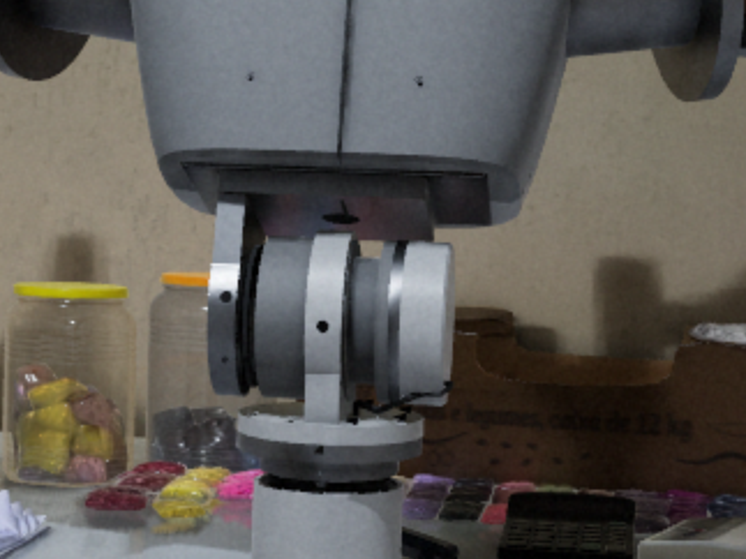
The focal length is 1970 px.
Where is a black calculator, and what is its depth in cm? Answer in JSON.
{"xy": [576, 539], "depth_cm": 172.6}
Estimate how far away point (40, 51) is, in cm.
139.6
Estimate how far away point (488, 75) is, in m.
1.24
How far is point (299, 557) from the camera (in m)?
1.28
